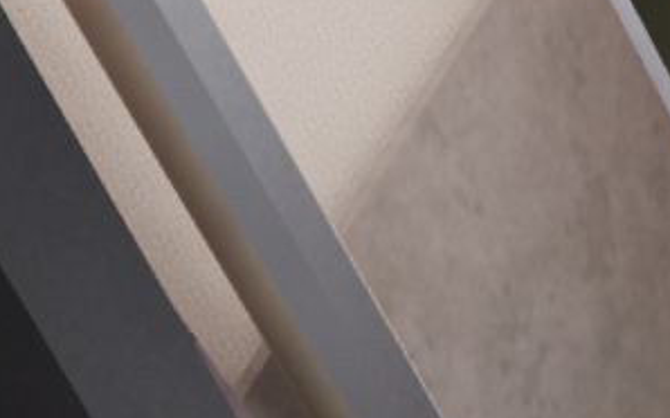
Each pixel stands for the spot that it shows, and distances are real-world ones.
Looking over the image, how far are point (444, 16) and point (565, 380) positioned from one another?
0.39 m

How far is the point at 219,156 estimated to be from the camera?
10.152 ft

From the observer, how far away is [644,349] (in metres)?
4.05

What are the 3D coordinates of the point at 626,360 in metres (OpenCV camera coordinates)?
(0.300, 0.156, 4.022)

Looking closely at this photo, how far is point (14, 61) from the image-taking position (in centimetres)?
305.4

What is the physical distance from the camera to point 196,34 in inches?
119.70

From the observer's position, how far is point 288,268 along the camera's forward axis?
315.2 cm

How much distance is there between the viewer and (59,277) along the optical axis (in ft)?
10.10

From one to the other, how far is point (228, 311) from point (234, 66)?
56.0 centimetres

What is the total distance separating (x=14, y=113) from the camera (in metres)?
3.05

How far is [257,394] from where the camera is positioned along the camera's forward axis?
3.50m

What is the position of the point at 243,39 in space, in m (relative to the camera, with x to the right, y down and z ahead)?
(-0.085, -0.159, 3.655)

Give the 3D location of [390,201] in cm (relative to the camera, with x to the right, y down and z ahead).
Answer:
(5.2, -0.7, 371.7)

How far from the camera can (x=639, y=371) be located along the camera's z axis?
4041mm
